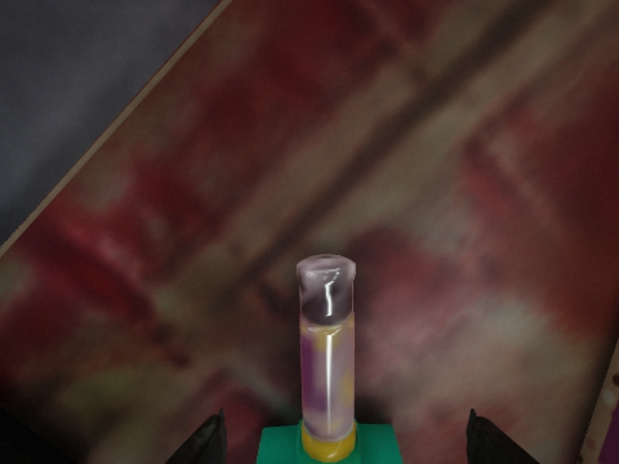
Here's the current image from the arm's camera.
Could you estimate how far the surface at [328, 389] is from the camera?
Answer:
The range from the camera to the surface at [328, 389] is 123 millimetres.
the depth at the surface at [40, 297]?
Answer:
In this image, the depth of the surface at [40, 297] is roughly 143 millimetres.
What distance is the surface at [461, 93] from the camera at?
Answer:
The depth of the surface at [461, 93] is 123 millimetres.
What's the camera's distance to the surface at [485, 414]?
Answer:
The depth of the surface at [485, 414] is 151 millimetres.
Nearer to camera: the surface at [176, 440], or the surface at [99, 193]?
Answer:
Checking the surface at [176, 440] against the surface at [99, 193], the one with less depth is the surface at [99, 193].
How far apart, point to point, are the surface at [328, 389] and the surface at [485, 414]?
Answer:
The 3D distance between the surface at [328, 389] and the surface at [485, 414] comes to 81 millimetres.
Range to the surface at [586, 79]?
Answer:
The depth at the surface at [586, 79] is 121 millimetres.
